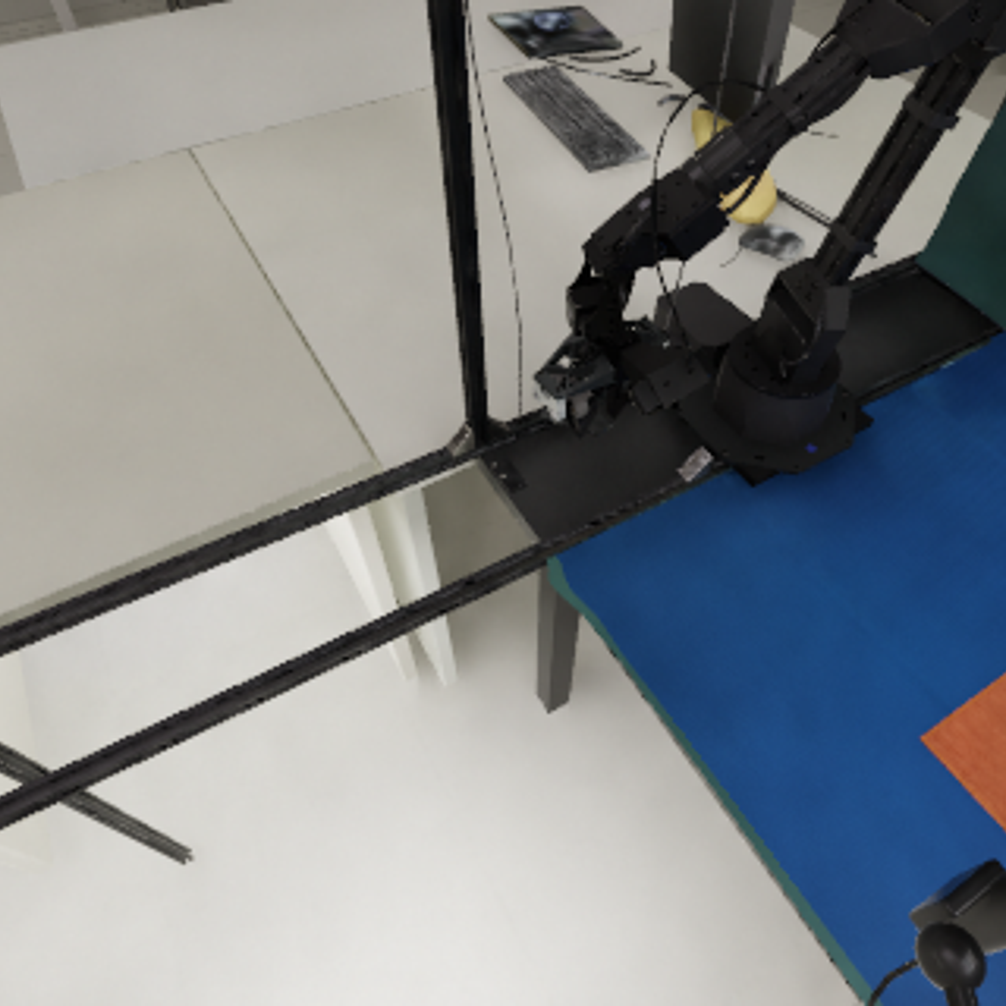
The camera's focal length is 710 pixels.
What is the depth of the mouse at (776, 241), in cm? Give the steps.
Real size ≈ 9.3 cm
Edge pixels: (745, 230), (801, 250)
Size in the image = √((801 − 745)² + (250 − 230)²) = 59 px
Distance = focal length × real size / size in the image = 710 × 9.3 / 59 = 111.9 cm
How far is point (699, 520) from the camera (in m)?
0.78
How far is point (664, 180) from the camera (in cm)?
59.9
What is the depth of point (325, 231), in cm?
116.9
